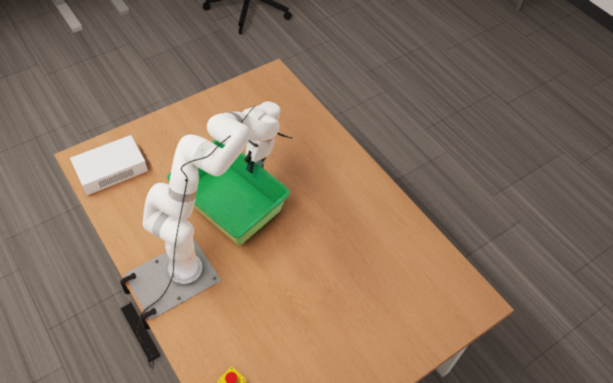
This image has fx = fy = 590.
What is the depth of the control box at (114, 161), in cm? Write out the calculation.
Real span ≈ 26.1 cm
Edge pixels: (78, 176), (140, 152)
Apparent span = √((140 - 78)² + (176 - 152)²) = 66 px
Depth = focal length · real span / apparent span = 590 · 26.1 / 66 = 233.3 cm
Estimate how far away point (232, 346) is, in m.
2.058
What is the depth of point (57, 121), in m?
3.598
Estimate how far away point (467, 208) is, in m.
3.344
